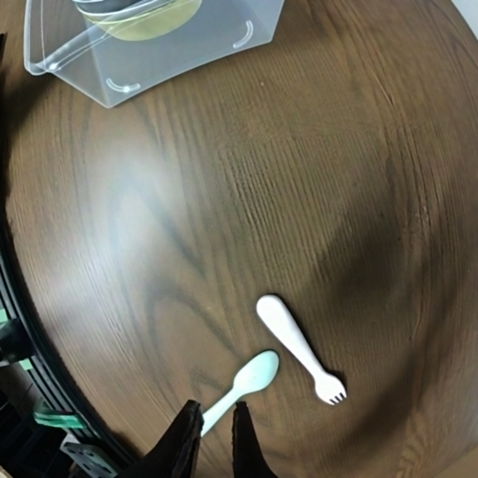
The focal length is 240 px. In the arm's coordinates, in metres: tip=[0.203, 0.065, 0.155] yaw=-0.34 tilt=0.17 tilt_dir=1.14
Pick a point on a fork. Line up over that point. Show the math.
Fork: pixel (300, 348)
Spot straight below the gripper: (226, 309)
Gap right in the picture ≈ 0.064 m
Gap up in the picture ≈ -0.034 m
Picture right, in the arm's axes = (cos(yaw), sin(yaw)) = (cos(-0.34), sin(-0.34)) = (0.943, -0.333)
Picture up, in the arm's axes = (-sin(yaw), cos(yaw)) = (0.333, 0.943)
Move = gap right × picture right + gap up × picture up = 0.064 × (0.943, -0.333) + (-0.034) × (0.333, 0.943) = (0.049, -0.053) m
Target = tip + move = (0.203, 0.065) + (0.049, -0.053) = (0.252, 0.012) m
Length of the move = √(0.049² + (-0.053)²) = 0.072 m
Lined up to begin with (within 0.02 m)? 0.072 ≥ 0.02, so no
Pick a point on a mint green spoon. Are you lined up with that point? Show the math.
Mint green spoon: pixel (254, 381)
Spot straight below the gripper: (226, 309)
Gap right in the picture ≈ 0.025 m
Gap up in the picture ≈ -0.067 m
Picture right, in the arm's axes = (cos(yaw), sin(yaw)) = (cos(-0.34), sin(-0.34)) = (0.943, -0.333)
Picture up, in the arm's axes = (-sin(yaw), cos(yaw)) = (0.333, 0.943)
Move = gap right × picture right + gap up × picture up = 0.025 × (0.943, -0.333) + (-0.067) × (0.333, 0.943) = (0.001, -0.072) m
Target = tip + move = (0.203, 0.065) + (0.001, -0.072) = (0.204, -0.007) m
Length of the move = √(0.001² + (-0.072)²) = 0.072 m
Lined up (within 0.02 m)? 0.072 ≥ 0.02, so no
